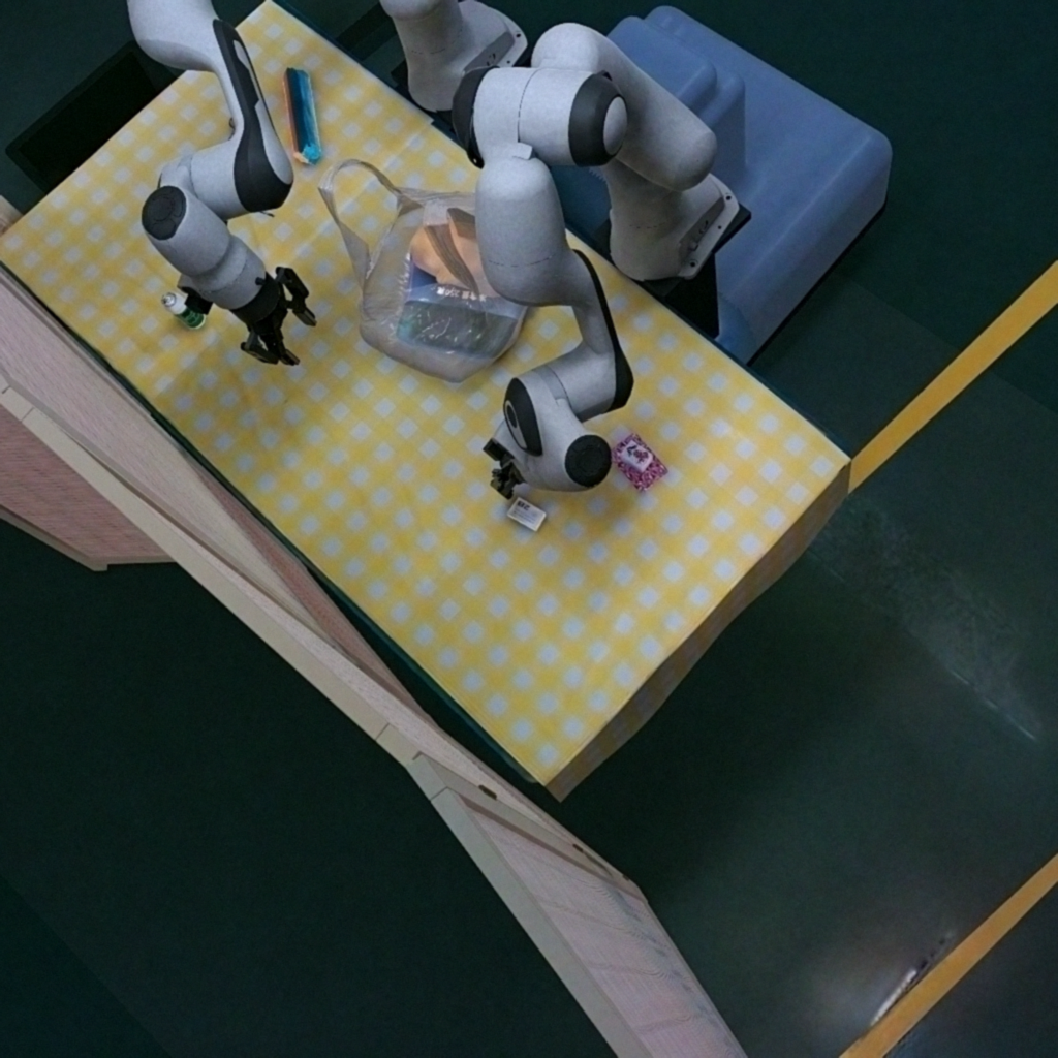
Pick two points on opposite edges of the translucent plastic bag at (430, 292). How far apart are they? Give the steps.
Real size ≈ 35.7 cm
Opposite edges: (370, 164), (470, 376)
Apparent size = √((470 - 370)² + (376 - 164)²) = 234 px
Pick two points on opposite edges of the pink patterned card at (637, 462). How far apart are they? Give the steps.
Real size ≈ 8.8 cm
Opposite edges: (620, 442), (655, 483)
Apparent size = √((655 - 620)² + (483 - 442)²) = 54 px
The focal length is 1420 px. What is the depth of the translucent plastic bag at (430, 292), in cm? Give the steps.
Depth = focal length · real size / apparent size = 1420 · 35.7 / 234 = 216.6 cm
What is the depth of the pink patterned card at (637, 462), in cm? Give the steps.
Depth = focal length · real size / apparent size = 1420 · 8.8 / 54 = 231.4 cm
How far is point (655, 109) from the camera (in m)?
1.889
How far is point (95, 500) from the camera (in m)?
2.650
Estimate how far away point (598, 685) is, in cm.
211.0
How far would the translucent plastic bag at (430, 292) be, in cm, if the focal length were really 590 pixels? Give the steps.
Depth = focal length · real size / apparent size = 590 · 35.7 / 234 = 90.0 cm
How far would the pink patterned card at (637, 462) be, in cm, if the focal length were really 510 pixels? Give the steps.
Depth = focal length · real size / apparent size = 510 · 8.8 / 54 = 83.1 cm
